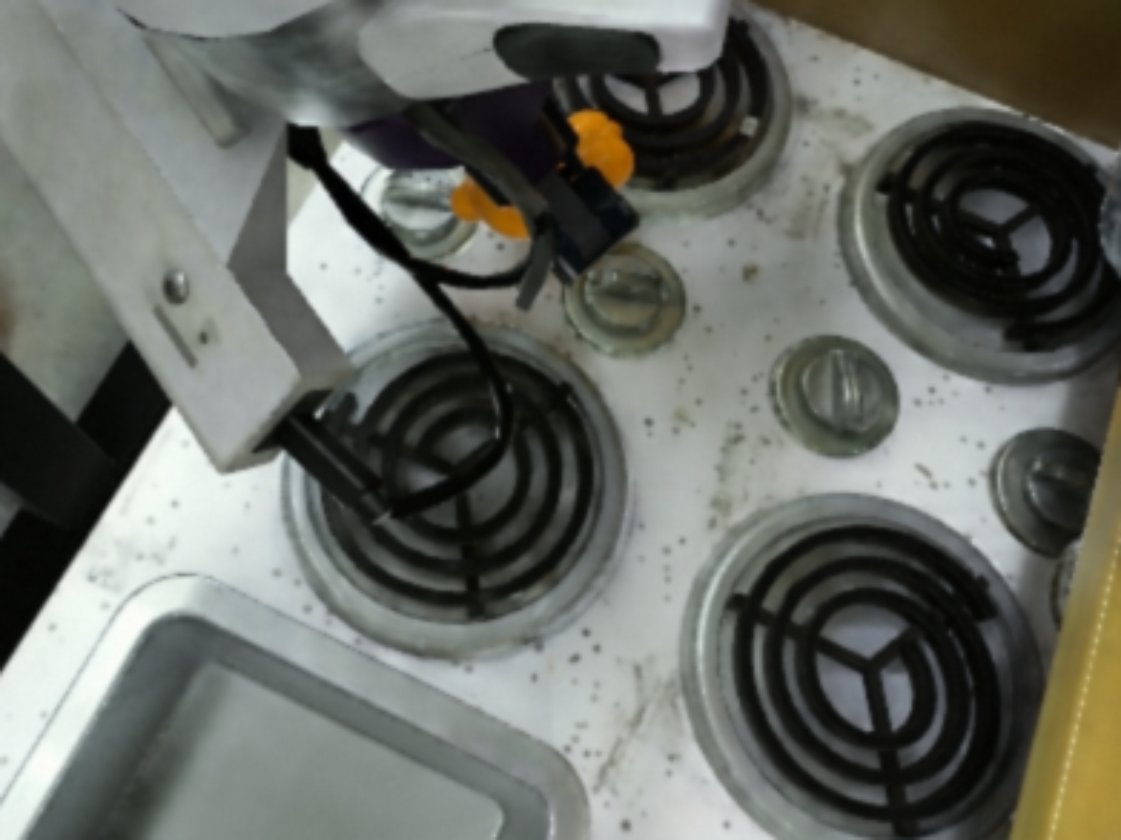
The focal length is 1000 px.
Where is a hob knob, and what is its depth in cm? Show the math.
Location: (858, 391)
Endpoints: (811, 361), (874, 424)
Size in the image = √((874 − 811)² + (424 − 361)²) = 89 px
Physical size ≈ 3.5 cm
Distance = focal length × physical size ÷ size in the image = 1000 × 3.5 ÷ 89 = 39.3 cm
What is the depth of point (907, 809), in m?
0.34
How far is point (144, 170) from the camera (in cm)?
22.7
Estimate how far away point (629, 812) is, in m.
0.35
